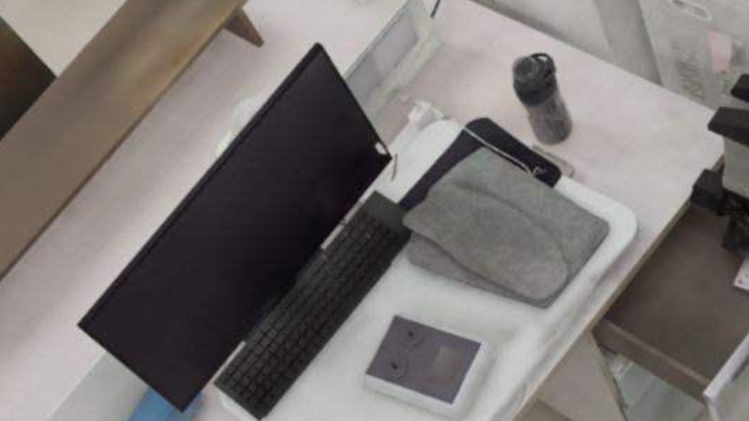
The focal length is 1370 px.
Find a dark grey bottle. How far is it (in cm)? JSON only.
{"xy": [544, 117], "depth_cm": 232.7}
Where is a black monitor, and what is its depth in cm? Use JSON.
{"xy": [162, 324], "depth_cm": 211.4}
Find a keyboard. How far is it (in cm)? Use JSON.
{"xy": [248, 385], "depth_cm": 230.2}
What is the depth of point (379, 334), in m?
2.28
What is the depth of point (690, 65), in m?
2.46
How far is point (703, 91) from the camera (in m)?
2.50
